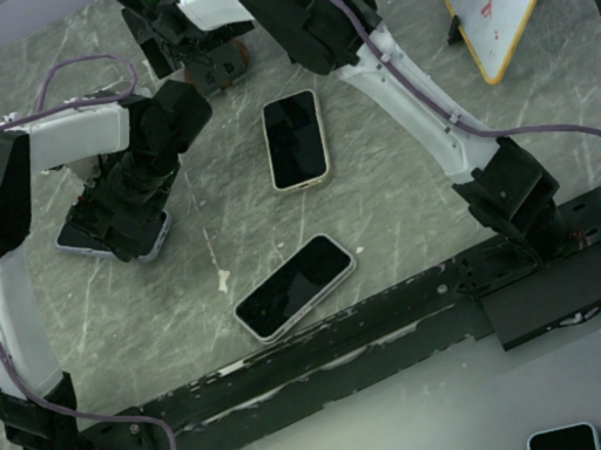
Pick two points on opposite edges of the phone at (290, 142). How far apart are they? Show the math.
Real size: about 7.9 cm
Edges: (266, 147), (325, 136)
Size in the image = sqrt((325 - 266)^2 + (147 - 136)^2) = 60 px
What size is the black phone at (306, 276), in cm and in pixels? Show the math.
Real size: about 15.2 cm
Edges: (247, 329), (341, 246)
Size in the image = sqrt((341 - 247)^2 + (329 - 246)^2) = 125 px
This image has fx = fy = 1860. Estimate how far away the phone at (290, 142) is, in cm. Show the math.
Depth = focal length * real size / size in the image = 1860 * 7.9 / 60 = 244.9 cm
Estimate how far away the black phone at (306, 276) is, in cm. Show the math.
Depth = focal length * real size / size in the image = 1860 * 15.2 / 125 = 226.2 cm
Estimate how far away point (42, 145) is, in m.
2.00
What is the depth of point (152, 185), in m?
2.19
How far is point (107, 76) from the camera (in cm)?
257.5
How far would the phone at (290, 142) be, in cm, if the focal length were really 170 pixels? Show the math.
Depth = focal length * real size / size in the image = 170 * 7.9 / 60 = 22.4 cm
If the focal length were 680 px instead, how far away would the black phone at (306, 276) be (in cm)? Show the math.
Depth = focal length * real size / size in the image = 680 * 15.2 / 125 = 82.7 cm
